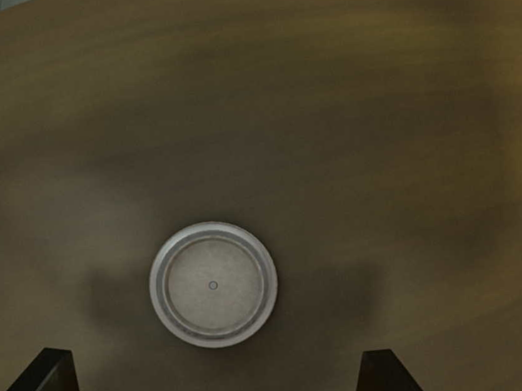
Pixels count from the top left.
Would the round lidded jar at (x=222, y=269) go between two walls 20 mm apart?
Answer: No
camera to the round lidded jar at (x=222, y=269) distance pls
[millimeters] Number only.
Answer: 172
